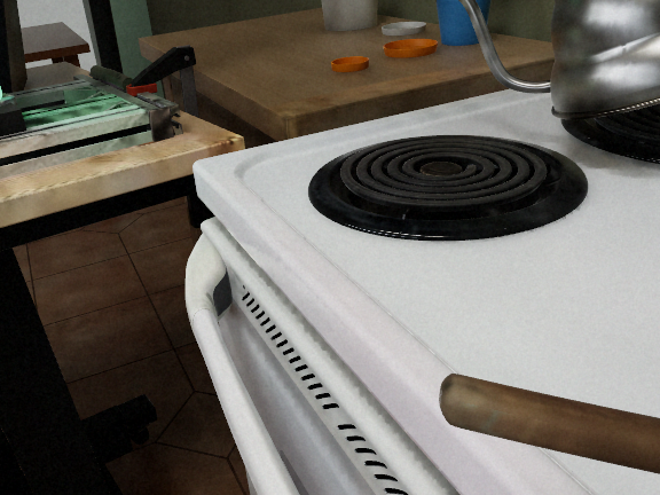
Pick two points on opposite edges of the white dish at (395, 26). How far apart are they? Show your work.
Real size ≈ 9.1 cm
Edge pixels: (381, 28), (426, 28)
Size in pixels = 426 − 381 = 45 px
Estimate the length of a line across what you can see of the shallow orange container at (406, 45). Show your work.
Real size ≈ 8.4 cm
Edge pixels: (383, 48), (436, 48)
Size in pixels = 436 − 383 = 53 px
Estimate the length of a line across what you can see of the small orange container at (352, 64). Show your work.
Real size ≈ 5.8 cm
Edge pixels: (331, 64), (368, 64)
Size in pixels = 368 − 331 = 37 px
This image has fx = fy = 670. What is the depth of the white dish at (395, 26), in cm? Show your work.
Distance from the camera = focal length × real size ÷ size in pixels = 670 × 9.1 ÷ 45 = 135.5 cm
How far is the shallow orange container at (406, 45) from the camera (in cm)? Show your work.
Distance from the camera = focal length × real size ÷ size in pixels = 670 × 8.4 ÷ 53 = 106.2 cm
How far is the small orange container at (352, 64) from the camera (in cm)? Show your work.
Distance from the camera = focal length × real size ÷ size in pixels = 670 × 5.8 ÷ 37 = 105.0 cm
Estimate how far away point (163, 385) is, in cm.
176.1
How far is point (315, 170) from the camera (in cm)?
53.1
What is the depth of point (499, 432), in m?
0.159
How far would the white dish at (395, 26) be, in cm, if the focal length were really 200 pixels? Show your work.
Distance from the camera = focal length × real size ÷ size in pixels = 200 × 9.1 ÷ 45 = 40.4 cm
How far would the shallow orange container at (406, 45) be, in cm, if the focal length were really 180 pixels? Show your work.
Distance from the camera = focal length × real size ÷ size in pixels = 180 × 8.4 ÷ 53 = 28.5 cm
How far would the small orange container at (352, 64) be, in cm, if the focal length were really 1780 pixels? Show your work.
Distance from the camera = focal length × real size ÷ size in pixels = 1780 × 5.8 ÷ 37 = 279.0 cm
